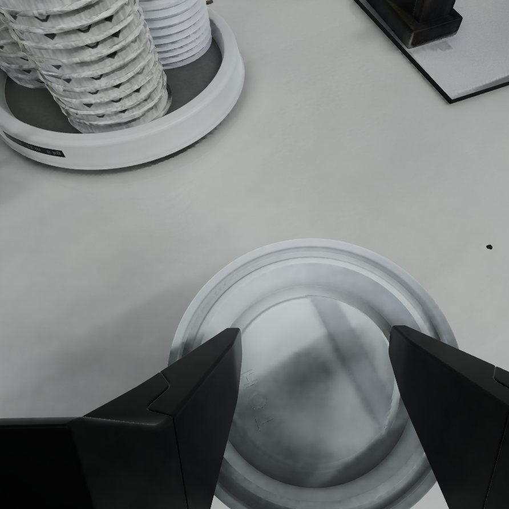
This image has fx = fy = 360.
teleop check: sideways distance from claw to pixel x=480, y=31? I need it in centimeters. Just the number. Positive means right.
20

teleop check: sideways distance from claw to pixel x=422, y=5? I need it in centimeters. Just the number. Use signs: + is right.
13

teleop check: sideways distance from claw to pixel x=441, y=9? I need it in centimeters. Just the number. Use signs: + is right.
15

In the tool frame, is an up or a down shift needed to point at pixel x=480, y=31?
up

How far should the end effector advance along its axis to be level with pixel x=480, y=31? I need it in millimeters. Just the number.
356

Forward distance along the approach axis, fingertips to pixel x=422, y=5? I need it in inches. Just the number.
13

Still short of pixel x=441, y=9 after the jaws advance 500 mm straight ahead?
No.

